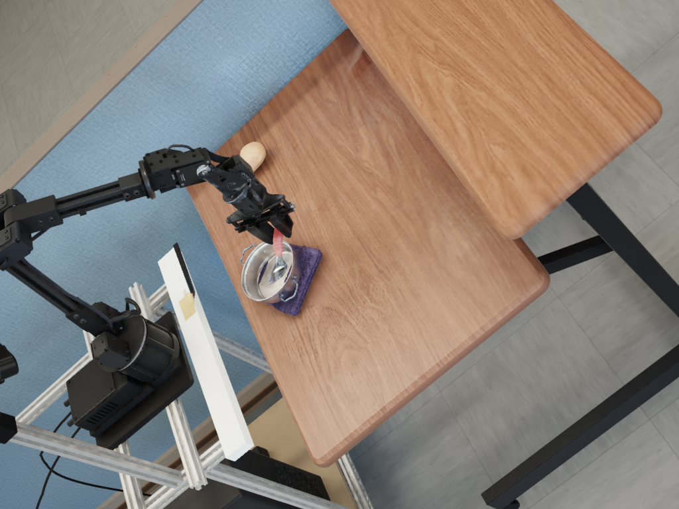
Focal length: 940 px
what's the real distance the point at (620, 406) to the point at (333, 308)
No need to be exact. 2 feet or so.
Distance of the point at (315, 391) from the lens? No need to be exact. Approximately 4 feet.
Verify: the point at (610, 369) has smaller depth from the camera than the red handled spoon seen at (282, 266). no
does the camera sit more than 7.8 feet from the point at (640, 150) no
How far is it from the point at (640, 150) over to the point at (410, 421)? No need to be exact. Close to 2 feet.
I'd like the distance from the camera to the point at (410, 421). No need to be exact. 6 feet.
